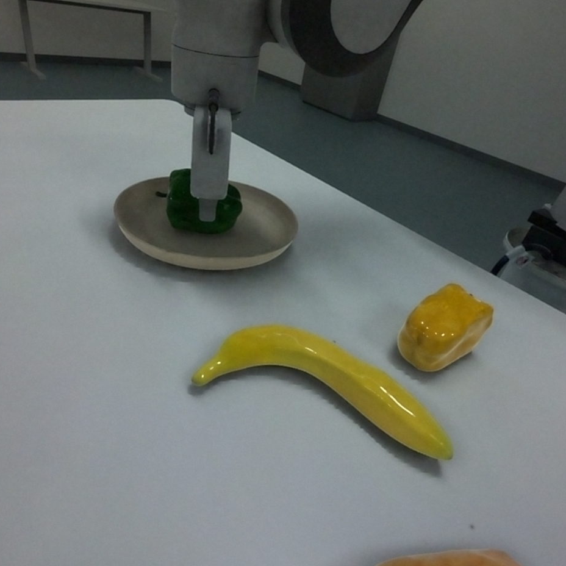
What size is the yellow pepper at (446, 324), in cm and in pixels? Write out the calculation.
Real size ~ 8.9 cm
Endpoints: (415, 366), (469, 294)
Size in the image = sqrt((469 - 415)**2 + (366 - 294)**2) = 90 px
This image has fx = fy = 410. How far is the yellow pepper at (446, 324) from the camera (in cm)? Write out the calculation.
Distance = focal length * real size / size in the image = 410 * 8.9 / 90 = 40.5 cm
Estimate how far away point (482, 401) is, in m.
0.363
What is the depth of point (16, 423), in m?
0.279
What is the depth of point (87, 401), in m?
0.301
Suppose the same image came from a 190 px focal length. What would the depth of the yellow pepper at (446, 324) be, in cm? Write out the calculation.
Distance = focal length * real size / size in the image = 190 * 8.9 / 90 = 18.8 cm
